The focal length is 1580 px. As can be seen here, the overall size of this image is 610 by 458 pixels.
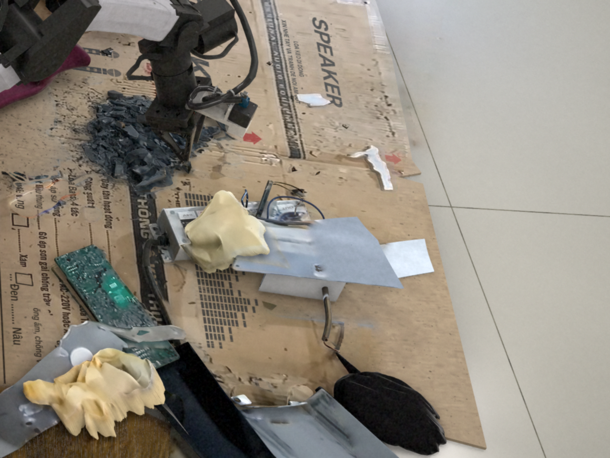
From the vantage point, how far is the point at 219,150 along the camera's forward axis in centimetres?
235.8

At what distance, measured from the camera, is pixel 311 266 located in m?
2.19

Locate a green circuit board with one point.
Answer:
(103, 289)

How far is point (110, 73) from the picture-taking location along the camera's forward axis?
2.39 m

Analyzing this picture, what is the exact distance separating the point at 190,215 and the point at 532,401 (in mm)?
550

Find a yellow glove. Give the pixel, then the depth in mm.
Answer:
[223,214], 2169 mm

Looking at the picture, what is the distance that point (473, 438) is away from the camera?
7.054 feet

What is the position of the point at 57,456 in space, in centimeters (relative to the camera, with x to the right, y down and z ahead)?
(-29.7, 27.3, 189.8)

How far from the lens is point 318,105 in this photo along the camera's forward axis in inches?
98.57

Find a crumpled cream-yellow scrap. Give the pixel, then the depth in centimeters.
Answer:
(129, 383), 197.0 centimeters

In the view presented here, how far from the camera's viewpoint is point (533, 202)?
99.95 inches

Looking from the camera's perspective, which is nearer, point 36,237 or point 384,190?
point 36,237

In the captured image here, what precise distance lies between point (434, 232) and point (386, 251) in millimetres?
113

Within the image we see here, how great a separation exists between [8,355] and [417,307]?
61.6 cm

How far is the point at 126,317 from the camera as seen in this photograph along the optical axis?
6.778ft

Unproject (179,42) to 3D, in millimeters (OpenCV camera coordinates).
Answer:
(-167, -248, 2095)

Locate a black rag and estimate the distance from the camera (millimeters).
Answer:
(384, 412), 2094 millimeters

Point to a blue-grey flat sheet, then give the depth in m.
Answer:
[306, 253], 2.192 m

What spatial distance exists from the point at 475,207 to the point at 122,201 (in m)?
0.59

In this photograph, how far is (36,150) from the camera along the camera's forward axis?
2.23m

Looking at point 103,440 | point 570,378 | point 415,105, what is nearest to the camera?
point 103,440

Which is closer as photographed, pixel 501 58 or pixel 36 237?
pixel 36 237
